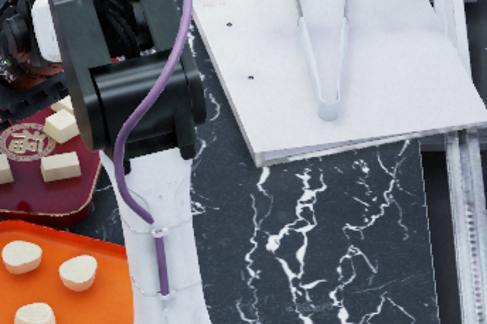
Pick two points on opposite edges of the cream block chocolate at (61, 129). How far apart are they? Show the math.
Real span ≈ 3.0 cm
Edge pixels: (53, 113), (67, 139)
Apparent span = √((67 - 53)² + (139 - 113)²) = 30 px
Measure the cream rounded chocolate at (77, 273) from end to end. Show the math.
Real span ≈ 3.3 cm
Edge pixels: (59, 273), (95, 273)
Apparent span = 95 - 59 = 36 px
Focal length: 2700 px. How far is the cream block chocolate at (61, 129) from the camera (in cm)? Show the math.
Distance = focal length × real span / apparent span = 2700 × 3.0 / 30 = 270.0 cm
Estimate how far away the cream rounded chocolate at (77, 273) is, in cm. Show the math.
Distance = focal length × real span / apparent span = 2700 × 3.3 / 36 = 247.5 cm
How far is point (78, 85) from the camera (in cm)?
201.9
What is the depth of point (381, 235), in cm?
245.8
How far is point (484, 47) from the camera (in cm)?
278.4
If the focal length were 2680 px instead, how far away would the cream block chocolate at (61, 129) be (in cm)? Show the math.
Distance = focal length × real span / apparent span = 2680 × 3.0 / 30 = 268.0 cm
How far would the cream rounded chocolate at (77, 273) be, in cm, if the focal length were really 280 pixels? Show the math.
Distance = focal length × real span / apparent span = 280 × 3.3 / 36 = 25.7 cm
